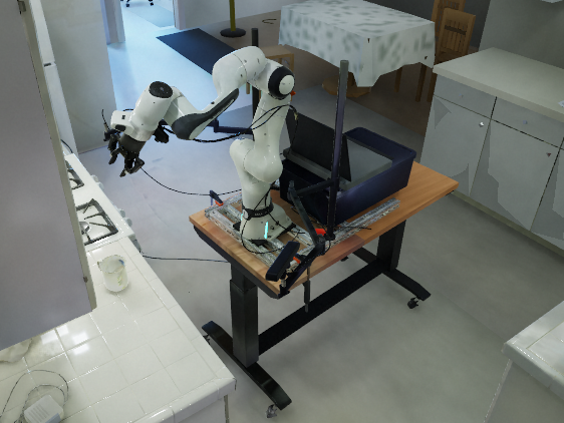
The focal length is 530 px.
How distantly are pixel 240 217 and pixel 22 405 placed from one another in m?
1.130

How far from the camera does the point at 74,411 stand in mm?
1438

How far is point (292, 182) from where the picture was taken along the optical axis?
6.226 ft

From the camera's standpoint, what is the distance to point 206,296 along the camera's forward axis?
3077mm

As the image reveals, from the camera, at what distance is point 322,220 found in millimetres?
2230

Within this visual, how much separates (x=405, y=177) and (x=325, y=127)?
59.6cm

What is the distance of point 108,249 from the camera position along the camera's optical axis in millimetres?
1986

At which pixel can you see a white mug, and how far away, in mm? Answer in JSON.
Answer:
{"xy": [109, 275], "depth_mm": 1742}

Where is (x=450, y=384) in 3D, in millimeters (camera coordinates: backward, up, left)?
(-2665, -831, -805)

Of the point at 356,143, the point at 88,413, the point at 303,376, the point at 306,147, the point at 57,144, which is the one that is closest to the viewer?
the point at 57,144

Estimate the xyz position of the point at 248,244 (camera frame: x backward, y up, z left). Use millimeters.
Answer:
(-2138, -130, 135)

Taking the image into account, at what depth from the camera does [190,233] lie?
3.541 meters

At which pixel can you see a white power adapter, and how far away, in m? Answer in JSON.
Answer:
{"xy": [39, 415], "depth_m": 1.390}

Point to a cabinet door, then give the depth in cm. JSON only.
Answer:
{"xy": [61, 163], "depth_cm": 92.1}

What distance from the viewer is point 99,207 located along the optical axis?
2188 mm

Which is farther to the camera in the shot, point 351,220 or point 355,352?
point 355,352

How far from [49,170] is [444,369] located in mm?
2345

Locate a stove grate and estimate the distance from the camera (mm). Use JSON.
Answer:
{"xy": [85, 205], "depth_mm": 2205}

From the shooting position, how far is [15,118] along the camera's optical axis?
2.731ft

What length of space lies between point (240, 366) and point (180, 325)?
97.2cm
